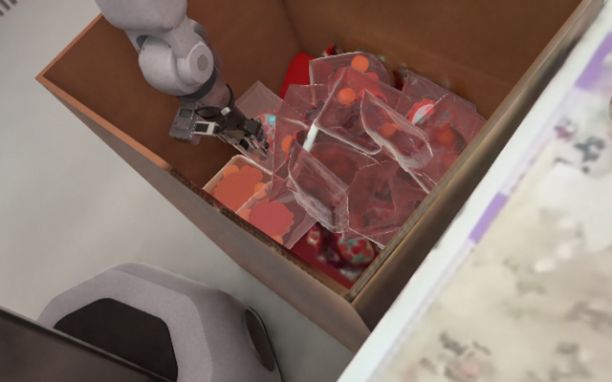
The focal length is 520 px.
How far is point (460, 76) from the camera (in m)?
0.803
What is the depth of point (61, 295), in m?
1.091
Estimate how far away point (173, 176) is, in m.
0.548
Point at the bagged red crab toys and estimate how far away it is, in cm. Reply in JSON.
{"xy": [336, 183], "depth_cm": 86.0}
